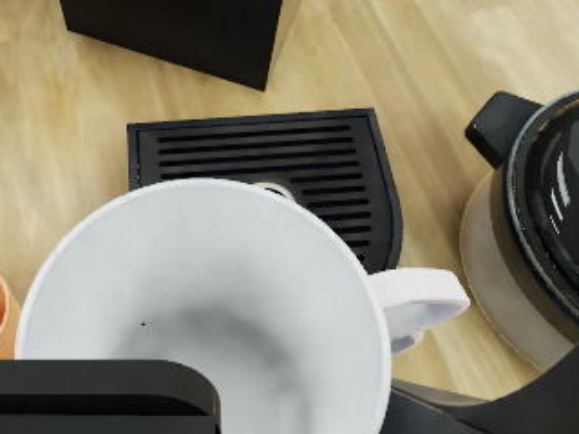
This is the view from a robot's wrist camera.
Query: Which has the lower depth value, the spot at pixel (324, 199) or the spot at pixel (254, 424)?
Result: The spot at pixel (254, 424)
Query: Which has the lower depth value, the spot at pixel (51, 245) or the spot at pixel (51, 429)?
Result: The spot at pixel (51, 429)
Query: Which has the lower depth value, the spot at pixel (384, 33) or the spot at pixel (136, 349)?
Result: The spot at pixel (136, 349)
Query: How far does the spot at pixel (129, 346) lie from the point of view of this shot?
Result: 177mm
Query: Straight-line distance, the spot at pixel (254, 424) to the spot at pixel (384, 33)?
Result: 254mm
